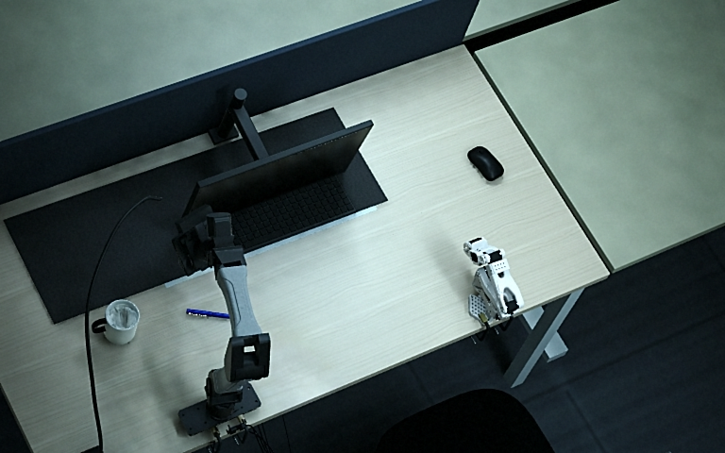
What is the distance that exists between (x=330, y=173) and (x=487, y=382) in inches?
40.66

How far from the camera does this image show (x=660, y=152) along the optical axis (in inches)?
201.72

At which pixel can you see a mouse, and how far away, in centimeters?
[496, 170], 494.0 centimeters

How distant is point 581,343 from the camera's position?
18.466 ft

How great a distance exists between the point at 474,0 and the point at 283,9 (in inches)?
21.30

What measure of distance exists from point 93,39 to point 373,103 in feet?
2.55

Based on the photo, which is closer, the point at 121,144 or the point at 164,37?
the point at 121,144

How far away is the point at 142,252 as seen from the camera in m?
4.63

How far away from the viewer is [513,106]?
510.0 cm

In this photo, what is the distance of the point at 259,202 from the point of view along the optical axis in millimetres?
4736

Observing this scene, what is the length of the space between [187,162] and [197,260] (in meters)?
0.55

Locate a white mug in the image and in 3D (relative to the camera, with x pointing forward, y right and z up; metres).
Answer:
(126, 336), at (4.456, -0.576, -0.269)

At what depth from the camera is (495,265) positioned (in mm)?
4615

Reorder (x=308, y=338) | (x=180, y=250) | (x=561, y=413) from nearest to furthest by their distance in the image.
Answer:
(x=180, y=250)
(x=308, y=338)
(x=561, y=413)

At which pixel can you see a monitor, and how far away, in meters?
(310, 159), 4.605 meters

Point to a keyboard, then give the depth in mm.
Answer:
(322,193), 4807 mm

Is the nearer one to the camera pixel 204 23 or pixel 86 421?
pixel 86 421

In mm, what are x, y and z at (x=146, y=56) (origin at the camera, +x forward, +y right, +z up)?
(4935, -584, 461)

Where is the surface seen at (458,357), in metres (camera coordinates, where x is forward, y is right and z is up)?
(5.517, 0.290, -0.396)

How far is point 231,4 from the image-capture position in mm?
5079

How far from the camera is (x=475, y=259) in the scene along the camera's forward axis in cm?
465.3
